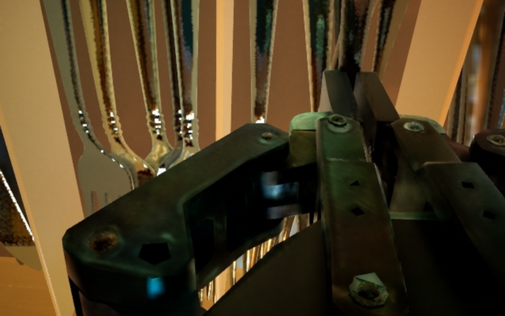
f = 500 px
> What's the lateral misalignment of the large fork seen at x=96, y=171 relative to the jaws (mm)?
101 mm to the left
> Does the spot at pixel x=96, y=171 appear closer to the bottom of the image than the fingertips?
yes
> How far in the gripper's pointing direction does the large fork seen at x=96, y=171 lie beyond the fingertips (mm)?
about 30 mm
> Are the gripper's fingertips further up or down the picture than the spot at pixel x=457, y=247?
up
